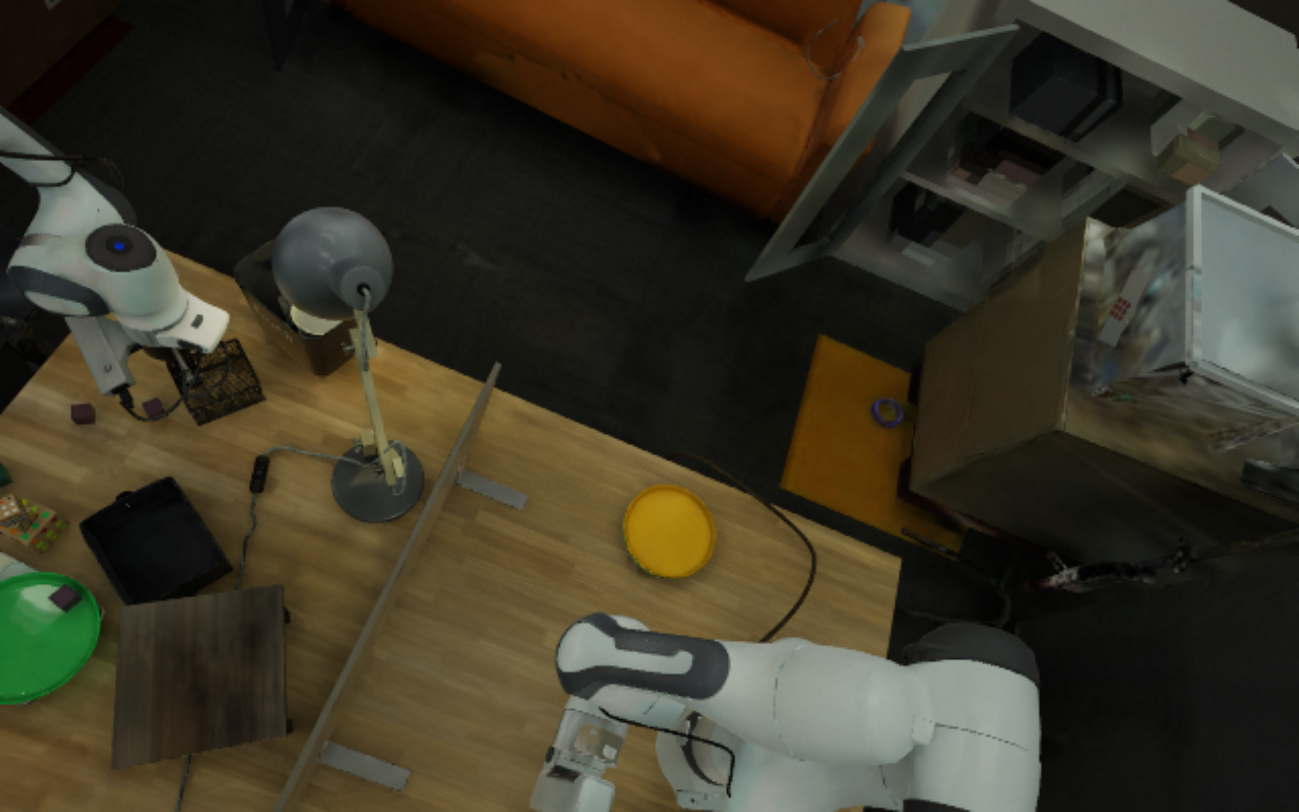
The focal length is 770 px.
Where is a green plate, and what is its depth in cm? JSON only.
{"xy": [35, 640], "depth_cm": 106.8}
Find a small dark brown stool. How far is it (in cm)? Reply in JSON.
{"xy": [181, 658], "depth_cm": 101.0}
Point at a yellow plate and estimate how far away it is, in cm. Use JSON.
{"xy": [664, 545], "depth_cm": 139.8}
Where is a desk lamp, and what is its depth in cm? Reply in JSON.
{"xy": [313, 273], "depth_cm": 96.0}
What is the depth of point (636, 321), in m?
2.470
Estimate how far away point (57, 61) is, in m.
2.295
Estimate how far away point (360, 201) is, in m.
2.377
